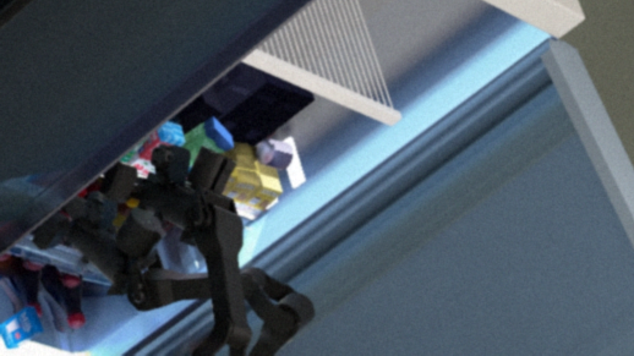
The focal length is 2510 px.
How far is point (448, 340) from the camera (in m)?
4.113
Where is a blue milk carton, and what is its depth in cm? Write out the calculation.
Location: (28, 323)
Endpoints: (13, 315), (28, 341)
Span in pixels = √((28 - 13)² + (341 - 315)²) = 30 px
Real span ≈ 5.2 cm
Depth = focal length · real span / span in pixels = 2510 · 5.2 / 30 = 435.1 cm
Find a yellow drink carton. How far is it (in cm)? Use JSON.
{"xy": [268, 184], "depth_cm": 430.1}
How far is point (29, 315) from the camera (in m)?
4.391
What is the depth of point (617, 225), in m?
3.955
